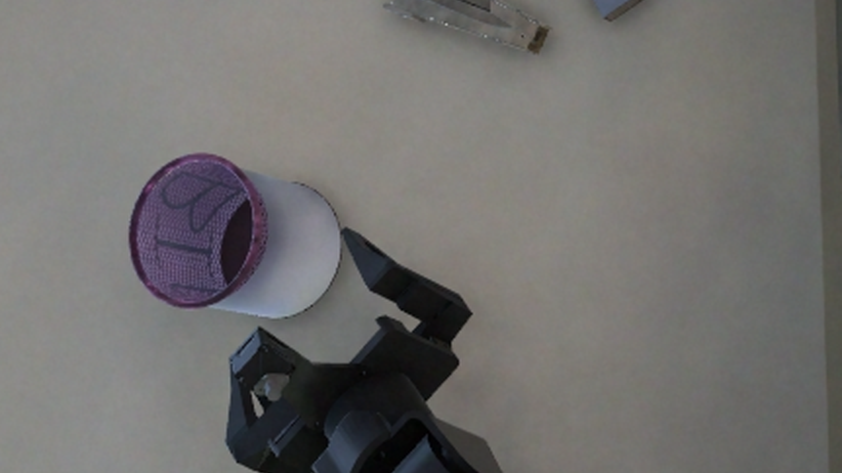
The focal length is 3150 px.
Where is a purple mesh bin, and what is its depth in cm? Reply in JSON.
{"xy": [274, 245], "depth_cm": 181.7}
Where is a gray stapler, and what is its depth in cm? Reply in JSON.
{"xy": [510, 34], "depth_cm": 182.6}
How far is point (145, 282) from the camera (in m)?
1.831
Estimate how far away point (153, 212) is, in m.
1.854
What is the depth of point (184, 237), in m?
1.884
